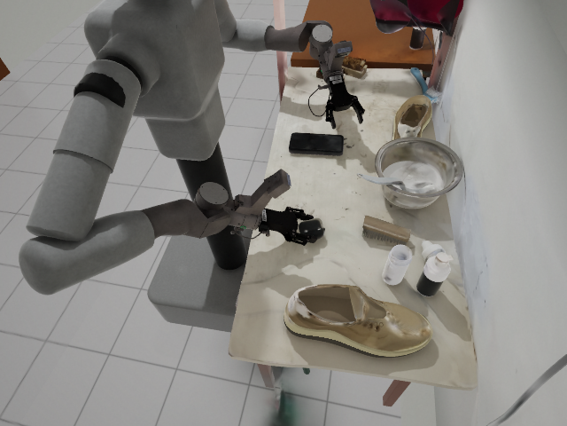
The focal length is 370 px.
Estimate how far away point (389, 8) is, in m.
1.094
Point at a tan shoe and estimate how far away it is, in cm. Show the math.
Pixel: (357, 330)
Endpoints: (288, 300), (430, 339)
Size in the image = sqrt((430 - 288)^2 + (339 - 300)^2) = 147 px
Real size: about 28.4 cm
Distance from the camera = focal length * real size / size in the image = 370 * 28.4 / 147 = 71.5 cm
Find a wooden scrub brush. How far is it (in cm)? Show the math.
Pixel: (388, 234)
Endpoints: (363, 226), (410, 235)
Size in the image = sqrt((410 - 363)^2 + (235 - 226)^2) = 48 px
Real size: about 11.1 cm
Distance from the camera = focal length * real size / size in the image = 370 * 11.1 / 48 = 85.6 cm
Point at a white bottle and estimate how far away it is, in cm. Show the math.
Pixel: (393, 263)
Endpoints: (387, 260), (406, 269)
Size in the image = sqrt((406 - 387)^2 + (269 - 260)^2) = 21 px
Real size: about 4.5 cm
Distance from the camera = focal length * real size / size in the image = 370 * 4.5 / 21 = 79.3 cm
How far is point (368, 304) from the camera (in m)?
0.709
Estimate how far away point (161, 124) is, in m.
0.873
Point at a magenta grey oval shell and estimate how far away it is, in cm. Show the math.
Pixel: (385, 11)
Endpoints: (374, 16), (410, 16)
Size in the image = 410 - 374 = 36 px
Real size: about 10.6 cm
Distance from the camera = focal length * real size / size in the image = 370 * 10.6 / 36 = 108.9 cm
